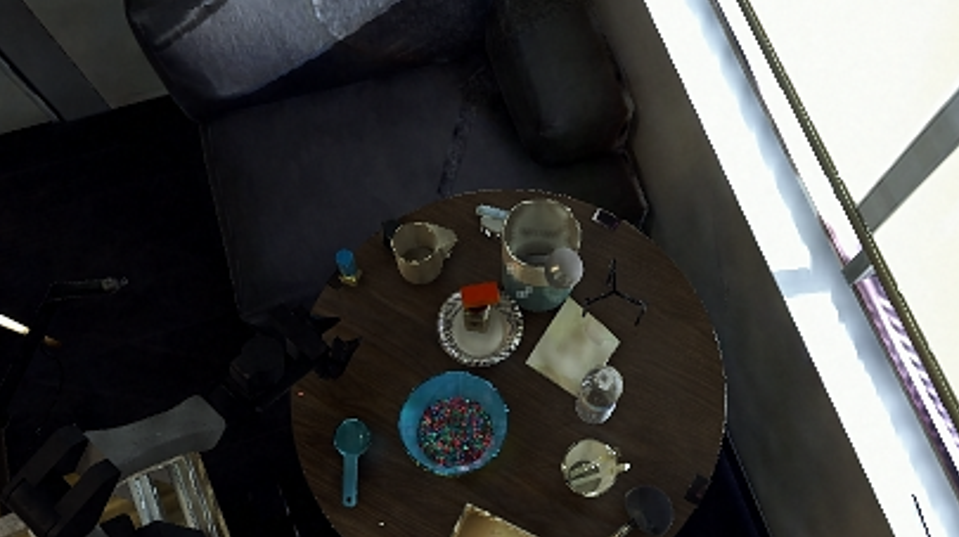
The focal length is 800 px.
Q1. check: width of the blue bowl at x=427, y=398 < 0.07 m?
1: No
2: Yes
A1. 1

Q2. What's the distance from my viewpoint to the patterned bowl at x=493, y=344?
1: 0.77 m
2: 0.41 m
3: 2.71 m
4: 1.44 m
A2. 4

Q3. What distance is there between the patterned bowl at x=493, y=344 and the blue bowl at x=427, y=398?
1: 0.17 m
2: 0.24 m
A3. 1

